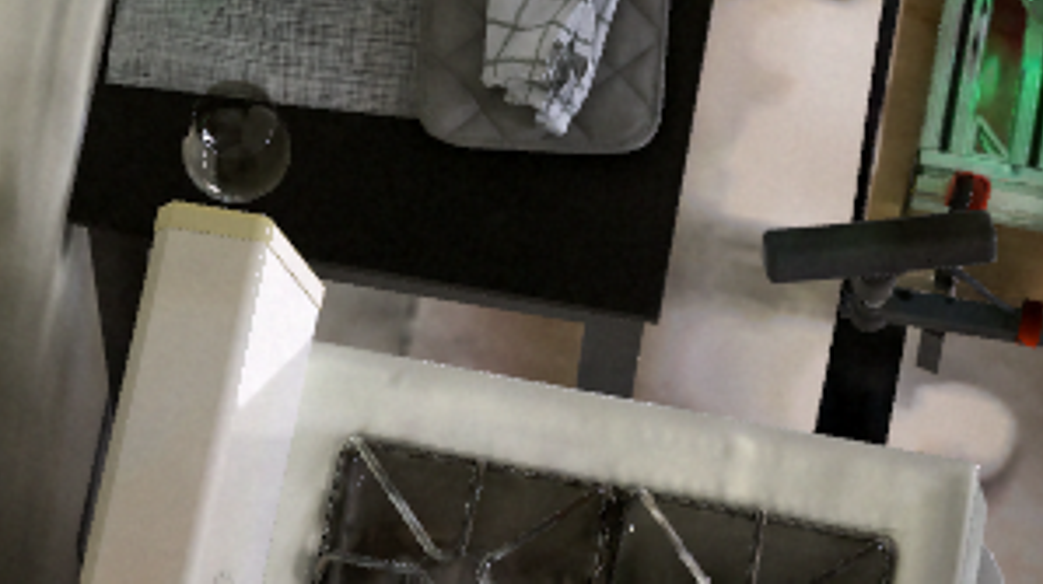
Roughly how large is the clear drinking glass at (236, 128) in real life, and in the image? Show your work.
Real span ~ 10.1 cm
Edge pixels: (236, 80), (236, 202)
Apparent span = 202 - 80 = 122 px
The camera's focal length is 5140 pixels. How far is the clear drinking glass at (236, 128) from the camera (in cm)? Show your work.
Distance = focal length * real span / apparent span = 5140 * 10.1 / 122 = 425.5 cm
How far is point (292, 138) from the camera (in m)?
4.321
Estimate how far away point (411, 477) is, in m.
4.067
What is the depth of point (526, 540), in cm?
399.0
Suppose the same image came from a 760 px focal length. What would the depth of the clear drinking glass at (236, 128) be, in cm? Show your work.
Distance = focal length * real span / apparent span = 760 * 10.1 / 122 = 62.9 cm
